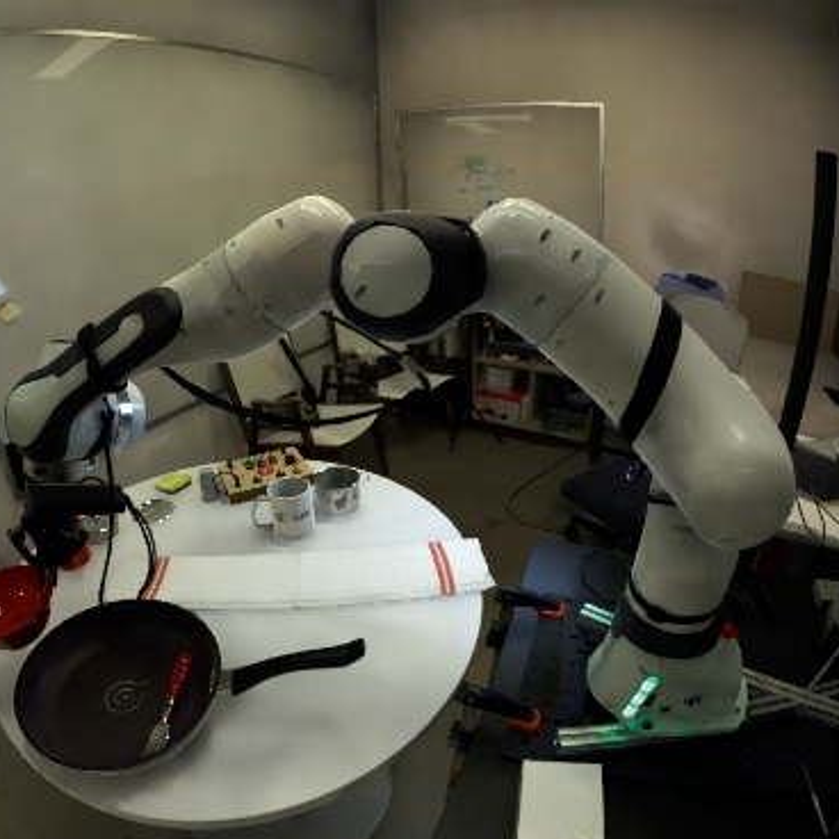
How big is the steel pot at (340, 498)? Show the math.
True span ≈ 8.9 cm
Opposite edges: (314, 492), (359, 492)
Span in pixels = 359 - 314 = 45 px
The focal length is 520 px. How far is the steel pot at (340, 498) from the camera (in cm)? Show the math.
Distance = focal length · true span / span in pixels = 520 · 8.9 / 45 = 102.8 cm
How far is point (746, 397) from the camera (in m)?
0.340
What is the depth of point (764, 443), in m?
0.307
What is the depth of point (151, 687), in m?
0.640
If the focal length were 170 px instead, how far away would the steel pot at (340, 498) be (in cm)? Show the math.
Distance = focal length · true span / span in pixels = 170 · 8.9 / 45 = 33.6 cm
